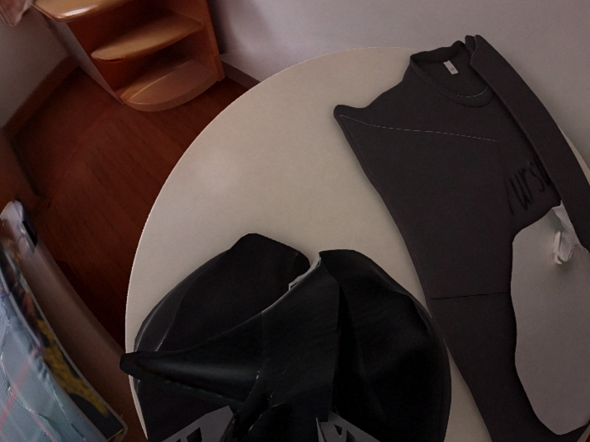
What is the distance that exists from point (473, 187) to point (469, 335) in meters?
0.171

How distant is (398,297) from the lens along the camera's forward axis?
11.3 cm

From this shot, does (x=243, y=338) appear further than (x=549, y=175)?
No

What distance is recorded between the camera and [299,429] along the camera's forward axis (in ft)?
0.261

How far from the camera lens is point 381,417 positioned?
0.086m

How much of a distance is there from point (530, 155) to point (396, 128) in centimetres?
23.1

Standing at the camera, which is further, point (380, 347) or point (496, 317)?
point (496, 317)

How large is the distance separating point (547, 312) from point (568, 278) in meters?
0.063

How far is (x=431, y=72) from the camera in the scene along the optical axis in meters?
0.351

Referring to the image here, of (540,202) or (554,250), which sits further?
(540,202)

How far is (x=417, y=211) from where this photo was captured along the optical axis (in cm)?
28.6

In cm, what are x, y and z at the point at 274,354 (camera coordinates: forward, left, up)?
(10.8, 0.8, -5.4)

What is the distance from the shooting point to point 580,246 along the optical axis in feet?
0.864

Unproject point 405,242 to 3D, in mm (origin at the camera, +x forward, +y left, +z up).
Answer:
(281, -114, -22)

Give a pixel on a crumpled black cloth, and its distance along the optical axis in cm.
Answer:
(361,315), 10.7 cm

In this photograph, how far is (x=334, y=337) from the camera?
0.325ft

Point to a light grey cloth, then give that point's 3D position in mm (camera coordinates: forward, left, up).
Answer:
(553, 321), at (242, -325, -127)

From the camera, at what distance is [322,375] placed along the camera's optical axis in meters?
0.093

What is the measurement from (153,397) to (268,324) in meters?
0.143
